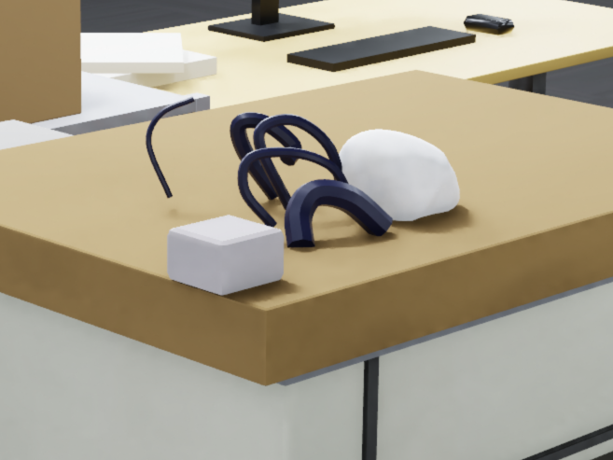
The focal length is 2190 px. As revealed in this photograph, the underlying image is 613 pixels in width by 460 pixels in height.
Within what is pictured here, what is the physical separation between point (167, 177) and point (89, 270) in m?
0.158

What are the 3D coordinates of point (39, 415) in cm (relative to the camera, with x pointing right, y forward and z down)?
(-14.2, 116.4, 9.9)

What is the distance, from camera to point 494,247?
110.1cm

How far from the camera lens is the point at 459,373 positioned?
1117mm

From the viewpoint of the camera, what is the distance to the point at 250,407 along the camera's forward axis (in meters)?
1.043

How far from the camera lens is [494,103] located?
4.691 feet

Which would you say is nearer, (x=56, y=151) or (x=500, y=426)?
(x=500, y=426)

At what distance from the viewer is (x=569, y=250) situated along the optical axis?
1.147 m

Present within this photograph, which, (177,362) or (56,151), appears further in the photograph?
(56,151)

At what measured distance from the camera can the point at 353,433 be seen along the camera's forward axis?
41.98 inches

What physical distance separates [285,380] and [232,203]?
0.176 meters

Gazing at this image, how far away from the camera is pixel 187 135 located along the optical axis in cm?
132.5

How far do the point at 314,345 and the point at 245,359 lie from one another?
35 millimetres

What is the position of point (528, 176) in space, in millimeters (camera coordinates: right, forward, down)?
(125, 1239, -30)

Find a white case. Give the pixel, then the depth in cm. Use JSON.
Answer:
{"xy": [218, 241], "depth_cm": 100.6}

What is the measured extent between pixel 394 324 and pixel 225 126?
0.327 meters

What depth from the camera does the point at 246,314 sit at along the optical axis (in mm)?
1000
